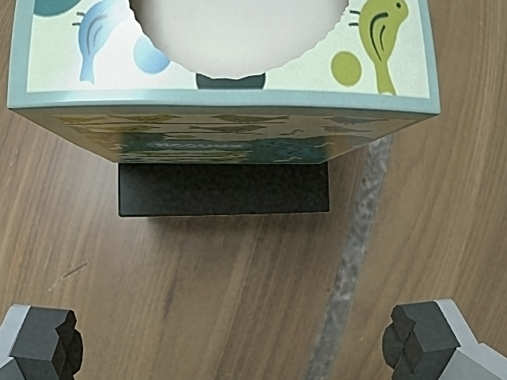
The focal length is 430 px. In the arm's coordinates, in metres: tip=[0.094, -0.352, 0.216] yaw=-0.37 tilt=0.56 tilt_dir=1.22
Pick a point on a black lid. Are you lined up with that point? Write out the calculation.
Black lid: pixel (214, 186)
Where the gripper would land: (219, 250)
Error right in the image ≈ -0.004 m
Error up in the image ≈ 0.041 m
Image right, in the arm's axes = (cos(yaw), sin(yaw)) = (cos(-0.37), sin(-0.37)) = (0.932, -0.362)
Image up, in the arm's axes = (-sin(yaw), cos(yaw)) = (0.362, 0.932)
Move = error right * image right + error up * image up = -0.004 * (0.932, -0.362) + 0.041 * (0.362, 0.932) = (0.011, 0.040) m
Goal = tip + move = (0.094, -0.352) + (0.011, 0.040) = (0.105, -0.312) m
Distance to move = sqrt(0.011^2 + 0.040^2) = 0.041 m
Lined up (within 0.02 m)? 0.041 >= 0.02, so no
